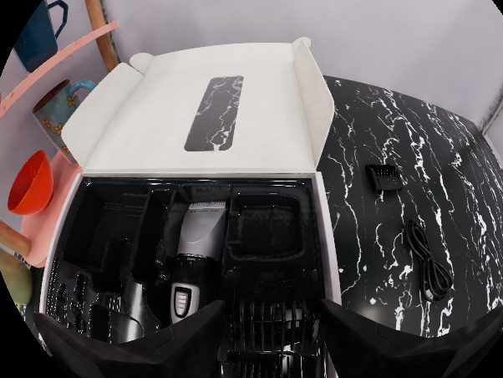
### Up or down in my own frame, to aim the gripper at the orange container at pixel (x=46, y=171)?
up

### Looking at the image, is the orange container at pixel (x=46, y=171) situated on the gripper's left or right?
left

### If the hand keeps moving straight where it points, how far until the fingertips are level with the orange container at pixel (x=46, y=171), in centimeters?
6.5 cm

